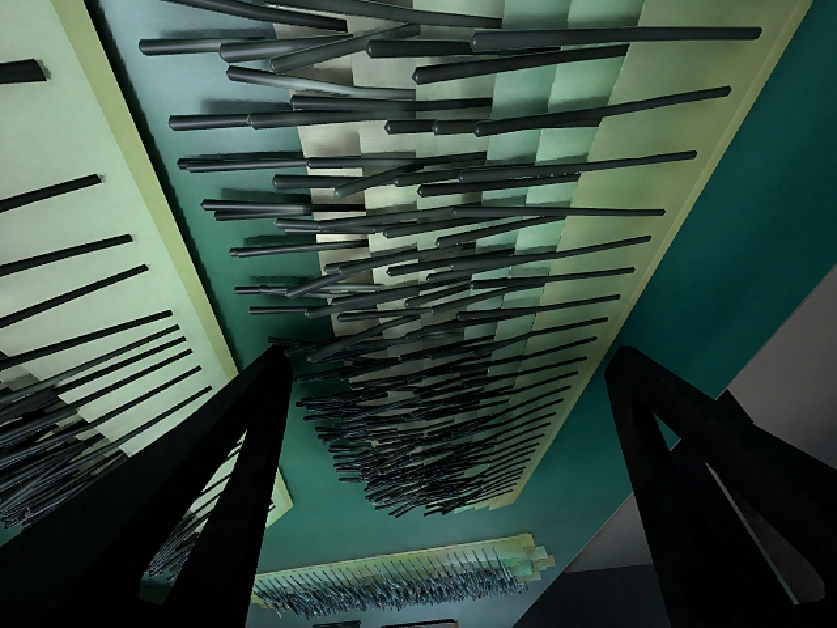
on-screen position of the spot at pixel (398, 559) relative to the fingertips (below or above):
Below.
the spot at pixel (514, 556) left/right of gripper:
Right.
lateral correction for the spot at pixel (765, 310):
Right.
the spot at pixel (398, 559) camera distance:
32 centimetres.
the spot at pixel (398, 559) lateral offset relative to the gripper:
Left: 3 centimetres.
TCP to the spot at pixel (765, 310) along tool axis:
1 centimetre.
